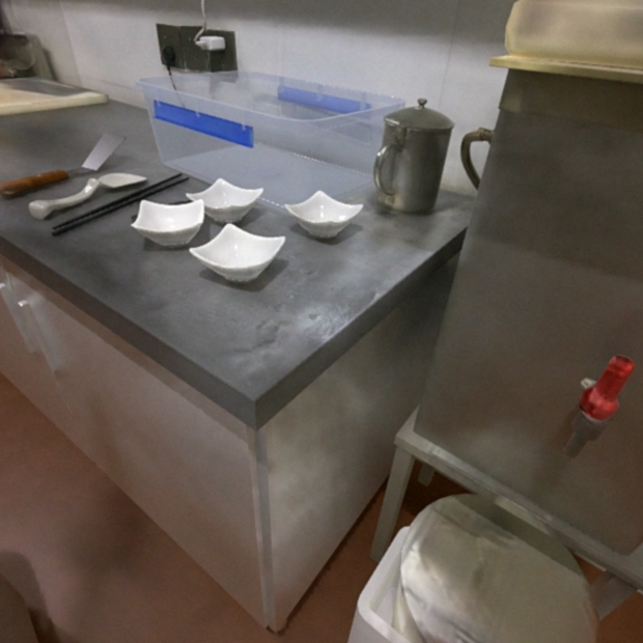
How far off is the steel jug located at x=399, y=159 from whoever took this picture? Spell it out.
Sixty-three centimetres.
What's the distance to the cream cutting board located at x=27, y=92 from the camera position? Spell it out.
One hundred nineteen centimetres.
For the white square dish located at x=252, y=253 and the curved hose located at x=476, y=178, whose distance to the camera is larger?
The curved hose.
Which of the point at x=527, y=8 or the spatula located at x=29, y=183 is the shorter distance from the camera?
The point at x=527, y=8.
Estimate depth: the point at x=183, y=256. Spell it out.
Fifty-three centimetres.
